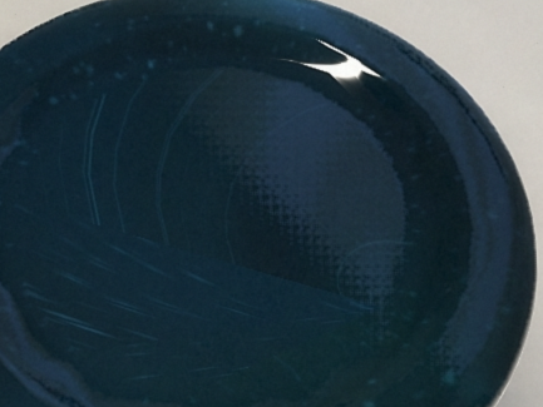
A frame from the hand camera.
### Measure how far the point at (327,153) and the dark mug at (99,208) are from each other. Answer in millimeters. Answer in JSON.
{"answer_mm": 35}

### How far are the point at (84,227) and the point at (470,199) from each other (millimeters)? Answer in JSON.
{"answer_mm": 55}

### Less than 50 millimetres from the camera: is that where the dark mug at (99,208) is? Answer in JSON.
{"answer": false}

